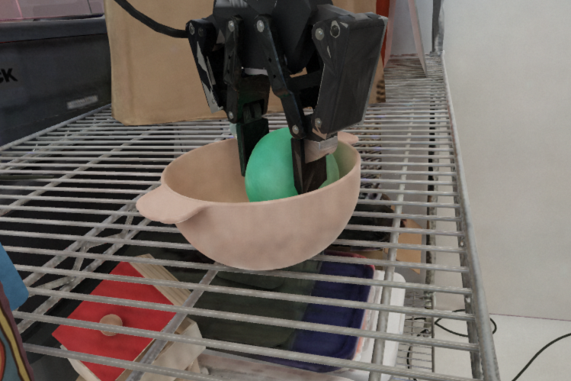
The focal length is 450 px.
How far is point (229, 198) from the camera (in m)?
0.33
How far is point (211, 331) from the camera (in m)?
0.72
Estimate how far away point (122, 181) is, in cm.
42.2
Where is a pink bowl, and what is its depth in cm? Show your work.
Location: (209, 221)
Opposite edges: (138, 210), (358, 197)
Apparent size = √((358 − 138)² + (210 − 197)²) = 220 px
Physical size ≈ 11.6 cm
Depth = focal length × physical size / apparent size = 450 × 11.6 / 220 = 23.7 cm
